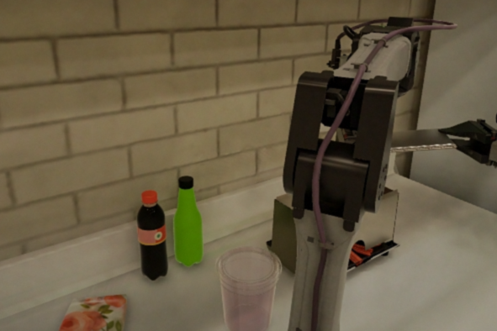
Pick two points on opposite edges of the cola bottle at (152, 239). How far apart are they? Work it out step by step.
Physical size ≈ 5.1 cm
Endpoints: (138, 241), (165, 239)
Size in pixels = √((165 − 138)² + (241 − 239)²) = 27 px
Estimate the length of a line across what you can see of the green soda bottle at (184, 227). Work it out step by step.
Physical size ≈ 5.9 cm
Endpoints: (173, 228), (202, 226)
Size in pixels = √((202 − 173)² + (228 − 226)²) = 29 px
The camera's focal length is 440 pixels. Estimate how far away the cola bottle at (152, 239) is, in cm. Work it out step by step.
Depth = focal length × physical size ÷ size in pixels = 440 × 5.1 ÷ 27 = 83.1 cm
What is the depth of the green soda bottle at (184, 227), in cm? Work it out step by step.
Depth = focal length × physical size ÷ size in pixels = 440 × 5.9 ÷ 29 = 89.5 cm
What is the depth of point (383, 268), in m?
0.934
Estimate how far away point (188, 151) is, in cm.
94.1
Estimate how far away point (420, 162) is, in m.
1.389
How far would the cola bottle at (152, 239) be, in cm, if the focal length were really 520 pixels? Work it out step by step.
Depth = focal length × physical size ÷ size in pixels = 520 × 5.1 ÷ 27 = 98.2 cm
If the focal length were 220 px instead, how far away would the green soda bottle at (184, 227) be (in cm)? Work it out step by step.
Depth = focal length × physical size ÷ size in pixels = 220 × 5.9 ÷ 29 = 44.8 cm
